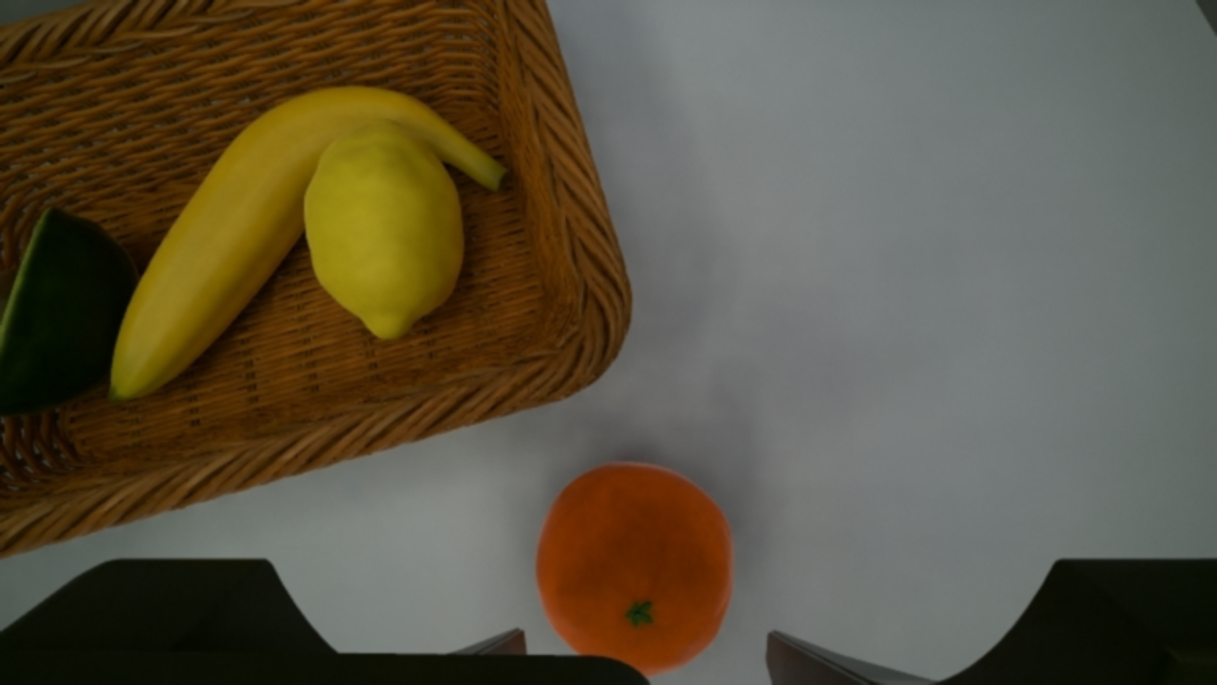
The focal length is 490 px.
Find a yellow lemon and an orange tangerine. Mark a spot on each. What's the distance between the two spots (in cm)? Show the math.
Yellow lemon: at (373, 216), depth ~ 17.0 cm
Orange tangerine: at (636, 600), depth ~ 15.5 cm
Offset in the image plane ~ 15.3 cm
Depth offset = 17.0 - 15.5 = 1.5 cm
Straight-line distance = sqrt(offset in the image plane**2 + depth offset**2) = sqrt(15.3**2 + 1.5**2) = 15.4 cm
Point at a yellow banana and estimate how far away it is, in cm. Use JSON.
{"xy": [230, 214], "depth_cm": 20.2}
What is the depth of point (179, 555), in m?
0.223
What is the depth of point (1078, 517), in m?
0.208
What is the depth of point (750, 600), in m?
0.209
